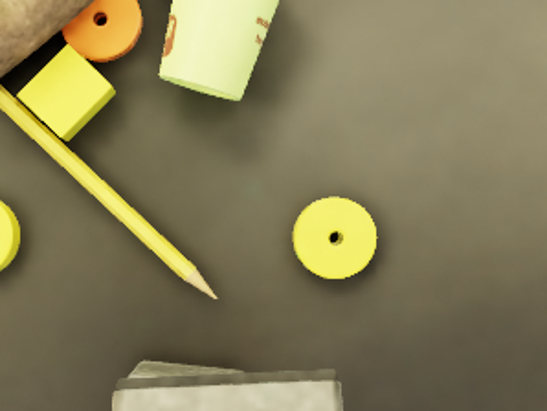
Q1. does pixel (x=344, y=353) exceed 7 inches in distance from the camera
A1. yes

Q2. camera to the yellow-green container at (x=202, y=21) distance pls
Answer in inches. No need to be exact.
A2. Around 10 inches.

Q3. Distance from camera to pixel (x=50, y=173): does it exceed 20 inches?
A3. no

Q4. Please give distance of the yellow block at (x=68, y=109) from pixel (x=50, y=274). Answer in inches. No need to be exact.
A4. The distance is about 3 inches.

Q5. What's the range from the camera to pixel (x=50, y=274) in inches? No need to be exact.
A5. The depth is 11 inches.

